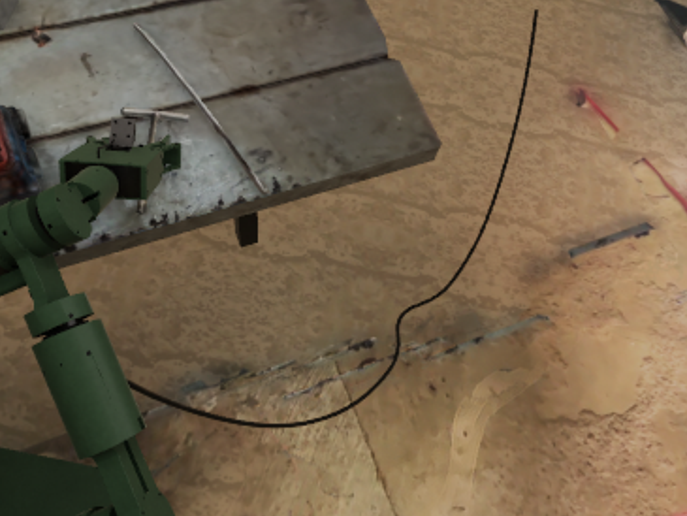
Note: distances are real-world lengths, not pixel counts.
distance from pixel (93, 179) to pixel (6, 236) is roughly 0.105 metres
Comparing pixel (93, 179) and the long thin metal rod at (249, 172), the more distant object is the long thin metal rod at (249, 172).
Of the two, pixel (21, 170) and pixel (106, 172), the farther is pixel (21, 170).
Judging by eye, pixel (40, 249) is 0.607 metres from the camera.
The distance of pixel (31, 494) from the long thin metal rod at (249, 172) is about 0.778 metres.
